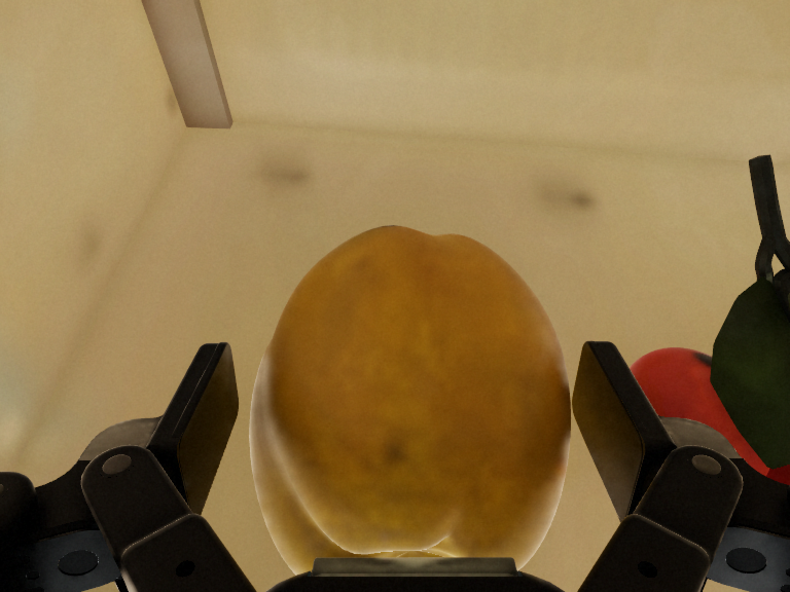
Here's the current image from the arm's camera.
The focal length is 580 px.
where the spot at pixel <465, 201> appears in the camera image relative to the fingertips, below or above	above
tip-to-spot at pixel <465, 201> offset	3cm to the right, 1cm up, 10cm forward
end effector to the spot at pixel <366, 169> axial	12cm
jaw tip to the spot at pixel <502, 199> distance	11cm
